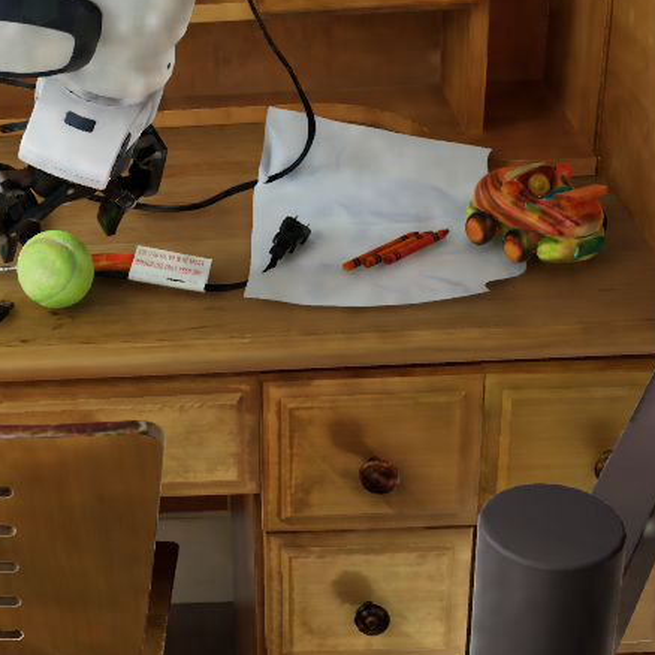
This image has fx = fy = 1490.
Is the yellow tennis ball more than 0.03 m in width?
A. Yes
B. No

A

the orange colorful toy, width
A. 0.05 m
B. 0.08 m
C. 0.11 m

B

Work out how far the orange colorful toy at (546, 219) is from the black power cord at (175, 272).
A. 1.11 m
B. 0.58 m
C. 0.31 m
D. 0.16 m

C

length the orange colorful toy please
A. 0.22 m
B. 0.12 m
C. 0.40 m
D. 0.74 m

B

